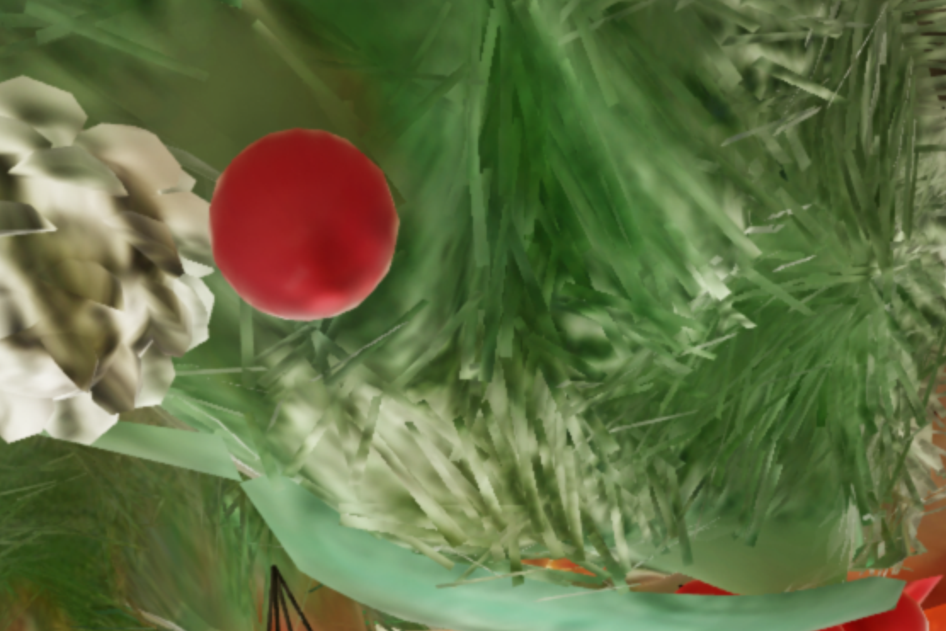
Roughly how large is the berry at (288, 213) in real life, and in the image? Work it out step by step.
Actual size ≈ 1.7 cm
Endpoints: (231, 163), (374, 289)
Size in the image = √((374 - 231)² + (289 - 163)²) = 191 px
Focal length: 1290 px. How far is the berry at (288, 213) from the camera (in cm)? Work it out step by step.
Distance from the camera = focal length · actual size / size in the image = 1290 · 1.7 / 191 = 11.5 cm
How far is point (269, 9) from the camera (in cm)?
12.3
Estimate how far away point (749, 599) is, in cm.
17.0
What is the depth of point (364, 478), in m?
0.143
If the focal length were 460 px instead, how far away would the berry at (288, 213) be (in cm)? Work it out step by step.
Distance from the camera = focal length · actual size / size in the image = 460 · 1.7 / 191 = 4.1 cm
